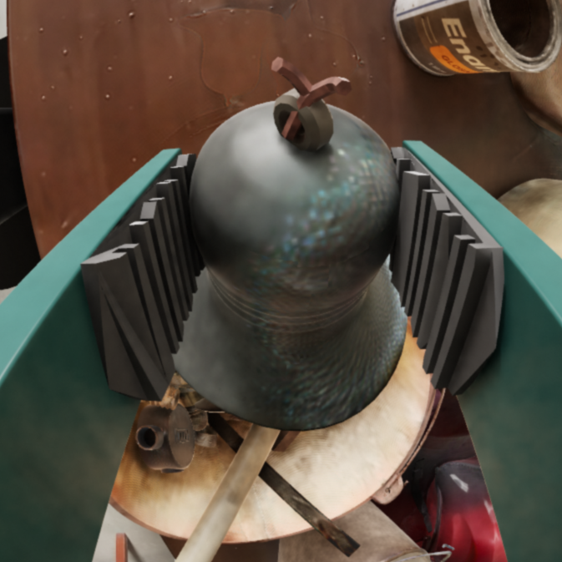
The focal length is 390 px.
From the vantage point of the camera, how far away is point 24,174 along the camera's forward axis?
0.930 ft

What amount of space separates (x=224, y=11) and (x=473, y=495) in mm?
751

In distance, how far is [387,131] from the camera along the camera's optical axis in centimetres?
35.4

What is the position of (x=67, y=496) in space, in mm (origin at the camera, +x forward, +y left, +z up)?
(31, 21, -22)

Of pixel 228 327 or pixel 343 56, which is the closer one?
pixel 228 327

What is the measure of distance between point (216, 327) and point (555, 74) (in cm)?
39.1

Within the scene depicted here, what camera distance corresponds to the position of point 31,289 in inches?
1.35

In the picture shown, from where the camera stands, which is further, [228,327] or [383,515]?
[383,515]

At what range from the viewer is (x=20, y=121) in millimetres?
264

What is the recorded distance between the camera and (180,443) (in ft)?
0.979

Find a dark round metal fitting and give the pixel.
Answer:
(177, 438)

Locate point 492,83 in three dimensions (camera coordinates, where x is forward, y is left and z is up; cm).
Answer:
(36.0, -24.6, 22.2)

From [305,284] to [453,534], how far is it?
27.21 inches

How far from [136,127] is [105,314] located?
1.006ft

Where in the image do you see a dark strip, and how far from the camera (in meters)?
(270,472), 0.322 meters

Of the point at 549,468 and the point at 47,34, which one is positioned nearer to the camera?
the point at 549,468

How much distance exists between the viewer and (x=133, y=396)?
0.048 m

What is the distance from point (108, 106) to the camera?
282 mm

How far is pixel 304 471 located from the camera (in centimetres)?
33.7
